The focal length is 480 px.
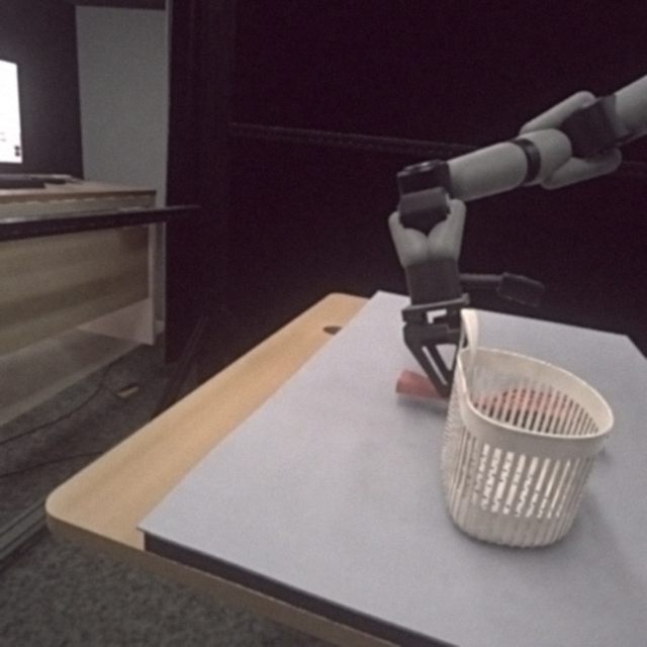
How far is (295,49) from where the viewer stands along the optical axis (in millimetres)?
1729

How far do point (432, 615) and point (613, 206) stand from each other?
1.685 m

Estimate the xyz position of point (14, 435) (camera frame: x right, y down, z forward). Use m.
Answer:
(-1.002, 0.362, 1.543)

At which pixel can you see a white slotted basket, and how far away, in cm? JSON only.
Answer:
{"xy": [561, 458], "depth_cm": 32.2}

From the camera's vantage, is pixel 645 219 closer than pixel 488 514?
No

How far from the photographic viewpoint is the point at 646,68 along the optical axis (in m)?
1.464

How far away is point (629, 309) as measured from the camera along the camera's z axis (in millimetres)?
1673

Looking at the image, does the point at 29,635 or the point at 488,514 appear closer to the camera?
the point at 488,514

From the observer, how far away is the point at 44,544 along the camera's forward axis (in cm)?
114.7

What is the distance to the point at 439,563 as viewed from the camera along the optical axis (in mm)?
335

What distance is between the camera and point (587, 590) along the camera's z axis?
0.326 m

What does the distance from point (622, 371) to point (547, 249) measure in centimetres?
107.1

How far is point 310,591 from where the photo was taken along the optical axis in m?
0.303

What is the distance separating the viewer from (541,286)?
477 mm

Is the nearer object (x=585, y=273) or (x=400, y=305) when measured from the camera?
(x=400, y=305)

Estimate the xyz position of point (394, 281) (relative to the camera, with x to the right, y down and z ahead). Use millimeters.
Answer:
(286, -168, 1910)

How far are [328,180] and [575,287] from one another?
99.1cm

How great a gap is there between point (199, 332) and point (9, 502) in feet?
2.568
